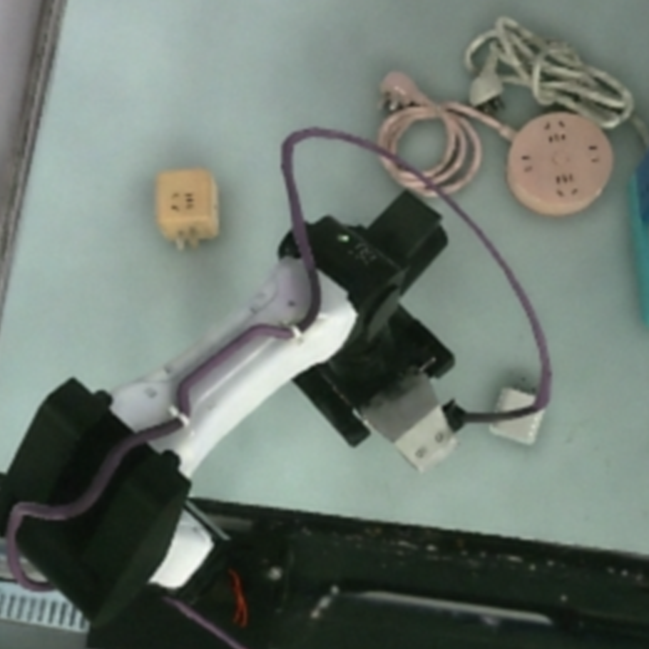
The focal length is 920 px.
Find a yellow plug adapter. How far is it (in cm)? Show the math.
Position in the image: (180, 192)
Opposite edges: (187, 169), (187, 238)
Apparent size = 238 − 169 = 69 px
Actual size ≈ 7.1 cm
Distance = focal length × actual size ÷ apparent size = 920 × 7.1 ÷ 69 = 94.7 cm
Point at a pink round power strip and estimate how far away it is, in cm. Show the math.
Position in the image: (550, 157)
Opposite edges: (504, 170), (611, 158)
Apparent size = √((611 − 504)² + (170 − 158)²) = 108 px
Actual size ≈ 10.4 cm
Distance = focal length × actual size ÷ apparent size = 920 × 10.4 ÷ 108 = 88.6 cm
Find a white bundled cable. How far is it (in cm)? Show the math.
Position in the image: (486, 83)
Opposite edges: (465, 63), (616, 79)
Apparent size = √((616 − 465)² + (79 − 63)²) = 152 px
Actual size ≈ 15.4 cm
Distance = focal length × actual size ÷ apparent size = 920 × 15.4 ÷ 152 = 93.2 cm
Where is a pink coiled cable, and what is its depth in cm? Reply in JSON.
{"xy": [401, 90], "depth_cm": 96.0}
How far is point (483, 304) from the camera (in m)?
0.937
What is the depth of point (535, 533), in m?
0.884
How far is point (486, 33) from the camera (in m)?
0.973
